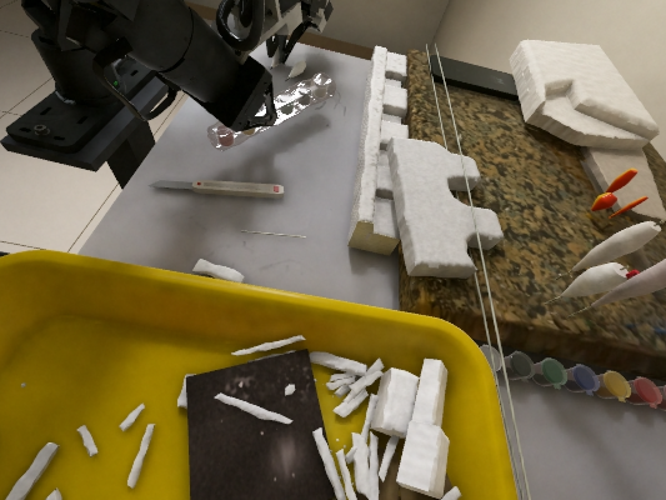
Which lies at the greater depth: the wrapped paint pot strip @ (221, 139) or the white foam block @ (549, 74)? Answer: the white foam block
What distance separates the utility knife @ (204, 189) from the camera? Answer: 32.9 cm
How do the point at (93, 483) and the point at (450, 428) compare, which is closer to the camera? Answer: the point at (93, 483)
